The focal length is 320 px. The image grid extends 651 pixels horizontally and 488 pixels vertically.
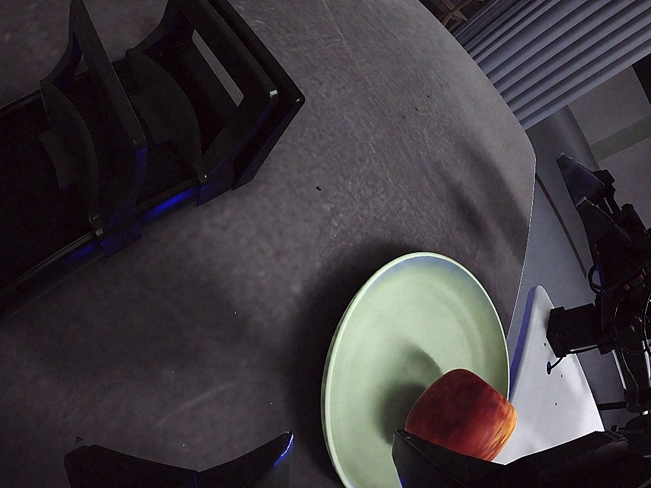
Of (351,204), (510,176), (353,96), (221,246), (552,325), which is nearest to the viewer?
(221,246)

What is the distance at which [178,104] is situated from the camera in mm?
153

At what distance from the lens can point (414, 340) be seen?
22.0 cm

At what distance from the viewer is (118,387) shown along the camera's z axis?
12.0 cm

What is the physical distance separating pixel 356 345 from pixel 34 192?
8.20 inches

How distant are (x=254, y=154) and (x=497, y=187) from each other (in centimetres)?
35.7

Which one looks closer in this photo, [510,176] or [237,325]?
[237,325]

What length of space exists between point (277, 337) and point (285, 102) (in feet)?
0.404

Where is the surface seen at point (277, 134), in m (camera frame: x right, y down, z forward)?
(-0.023, -0.054, 0.147)

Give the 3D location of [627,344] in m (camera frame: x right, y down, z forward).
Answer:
(0.413, 0.138, 0.276)

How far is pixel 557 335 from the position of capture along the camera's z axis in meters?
0.345

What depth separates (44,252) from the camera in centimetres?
11.1

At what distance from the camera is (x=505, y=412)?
0.490 ft

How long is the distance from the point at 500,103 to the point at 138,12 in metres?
0.639

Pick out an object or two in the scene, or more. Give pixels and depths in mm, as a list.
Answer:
- black plate rack (62, 201): 121 mm

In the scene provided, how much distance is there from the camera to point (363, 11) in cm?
35.9

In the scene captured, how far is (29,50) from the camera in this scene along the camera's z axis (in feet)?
0.405

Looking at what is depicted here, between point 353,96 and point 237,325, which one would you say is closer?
point 237,325
